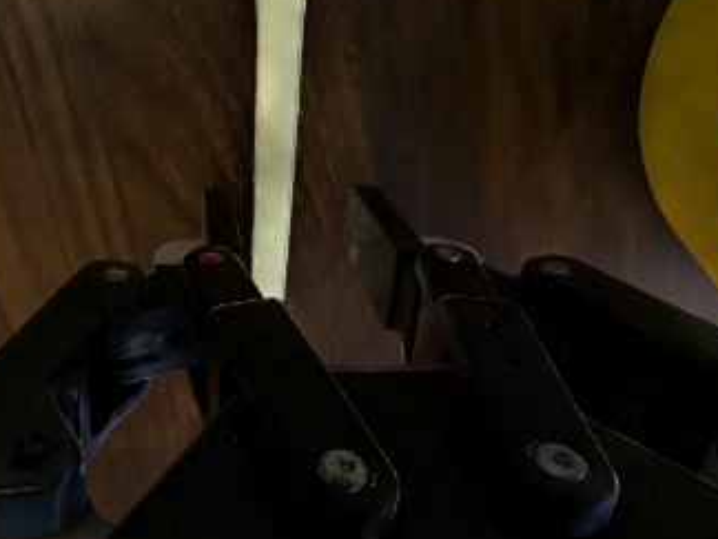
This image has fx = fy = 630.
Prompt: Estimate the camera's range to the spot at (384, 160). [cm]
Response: 19.5 centimeters

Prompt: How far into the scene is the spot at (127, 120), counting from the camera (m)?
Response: 0.167 meters

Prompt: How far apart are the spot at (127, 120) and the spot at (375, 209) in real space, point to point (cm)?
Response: 7.4 centimeters

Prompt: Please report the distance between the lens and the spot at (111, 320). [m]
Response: 0.105 meters

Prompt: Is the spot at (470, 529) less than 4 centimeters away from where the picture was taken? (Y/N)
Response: N

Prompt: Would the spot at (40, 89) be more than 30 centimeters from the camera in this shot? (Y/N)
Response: N

